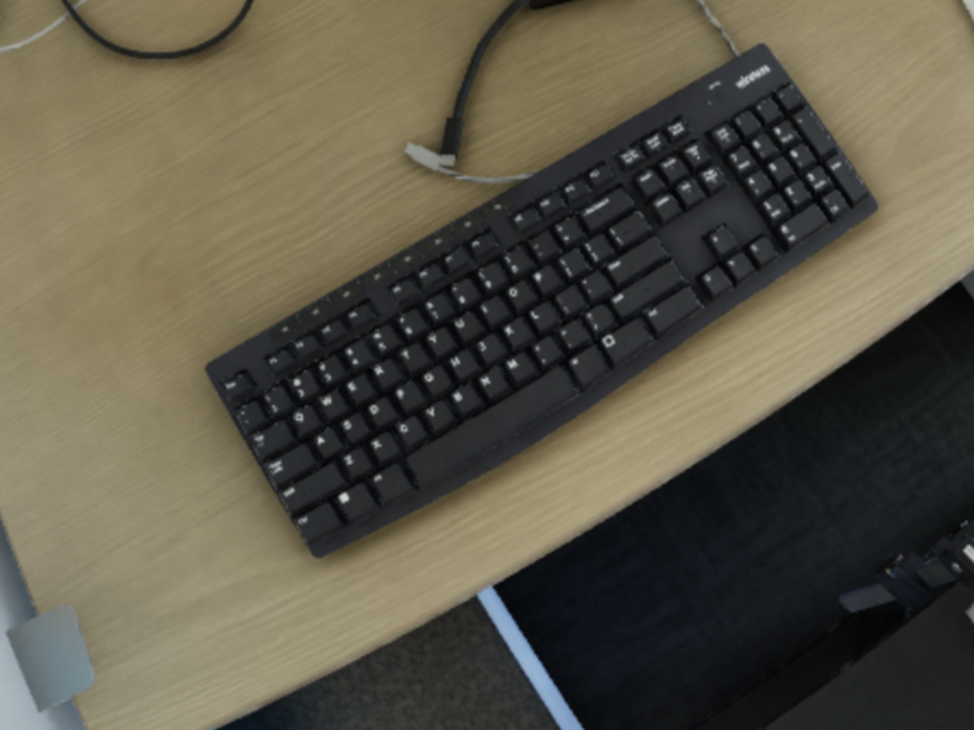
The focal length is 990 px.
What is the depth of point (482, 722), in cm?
69.0
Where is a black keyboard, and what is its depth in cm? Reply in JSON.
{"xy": [659, 216], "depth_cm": 61.2}
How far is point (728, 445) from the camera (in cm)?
128.7
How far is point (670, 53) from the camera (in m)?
0.693
